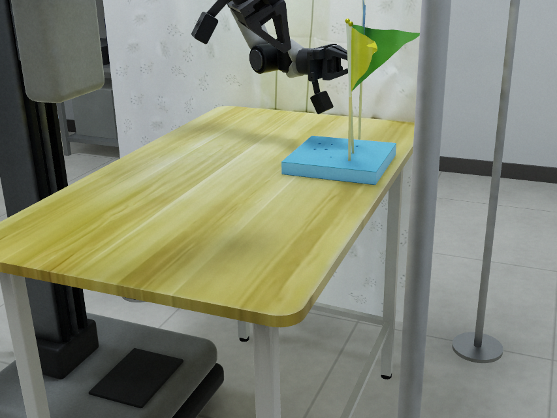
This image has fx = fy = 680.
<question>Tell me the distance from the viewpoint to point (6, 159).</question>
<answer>1.5 m.</answer>
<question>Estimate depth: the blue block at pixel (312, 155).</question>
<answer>1.4 m.</answer>
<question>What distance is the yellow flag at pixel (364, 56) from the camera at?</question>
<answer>1.2 m.</answer>
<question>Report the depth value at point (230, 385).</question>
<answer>1.9 m.</answer>
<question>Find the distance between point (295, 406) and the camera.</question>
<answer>1.9 m.</answer>
